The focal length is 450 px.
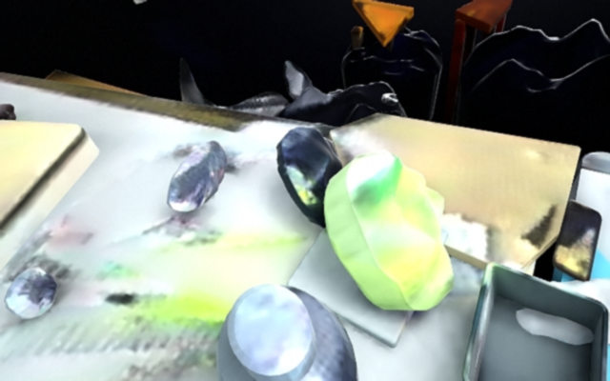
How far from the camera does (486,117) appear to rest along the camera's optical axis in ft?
3.49

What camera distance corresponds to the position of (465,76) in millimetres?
1134

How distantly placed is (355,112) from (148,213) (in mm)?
683

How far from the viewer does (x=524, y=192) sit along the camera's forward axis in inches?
16.97

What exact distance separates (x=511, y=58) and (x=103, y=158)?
0.93 meters

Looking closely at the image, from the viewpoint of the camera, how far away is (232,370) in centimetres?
24.1

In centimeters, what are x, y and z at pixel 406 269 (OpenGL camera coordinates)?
(7.4, -5.7, -33.2)

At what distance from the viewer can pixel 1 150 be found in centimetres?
50.1

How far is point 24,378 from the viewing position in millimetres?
374

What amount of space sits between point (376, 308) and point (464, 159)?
0.19 metres

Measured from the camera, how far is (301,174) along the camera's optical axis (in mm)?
418

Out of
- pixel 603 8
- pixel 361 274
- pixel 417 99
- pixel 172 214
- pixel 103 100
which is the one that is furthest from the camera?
pixel 603 8

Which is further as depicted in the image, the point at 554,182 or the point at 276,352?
the point at 554,182

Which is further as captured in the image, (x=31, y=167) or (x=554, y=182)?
(x=31, y=167)

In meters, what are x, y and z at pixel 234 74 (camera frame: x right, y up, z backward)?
(-0.297, 0.491, -1.925)

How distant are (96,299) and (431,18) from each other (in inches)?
78.12

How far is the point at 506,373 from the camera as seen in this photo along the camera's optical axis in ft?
1.09
